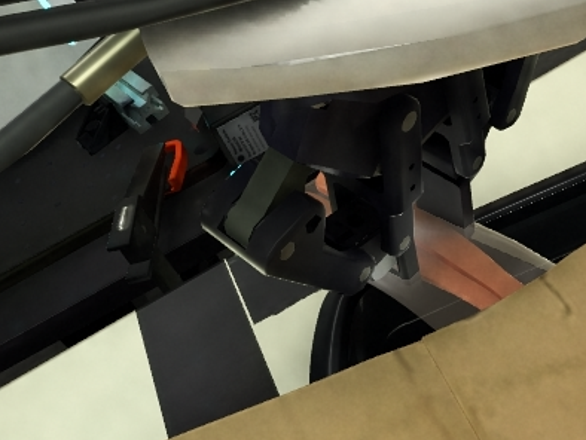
- please estimate depth for pixel 332,11
(A) 0.073 meters
(B) 0.114 meters
- B
- please estimate depth for pixel 385,240
(A) 0.272 meters
(B) 0.547 meters
(C) 0.386 meters
(D) 0.775 meters
- A
- please estimate depth for pixel 295,226
(A) 0.224 meters
(B) 0.322 meters
(C) 0.464 meters
(D) 0.667 meters
- A
- please estimate depth for pixel 92,82
(A) 0.164 meters
(B) 0.325 meters
- A
- please estimate depth for pixel 556,143
(A) 0.090 meters
(B) 0.043 meters
(C) 0.400 meters
(D) 0.190 meters
- C
- please estimate depth for pixel 48,262
(A) 0.141 meters
(B) 0.280 meters
(C) 0.558 meters
- C
- In this photo, does pixel 357,20 lie less than 0.078 meters from the point the shot was taken from?
(A) Yes
(B) No
- B
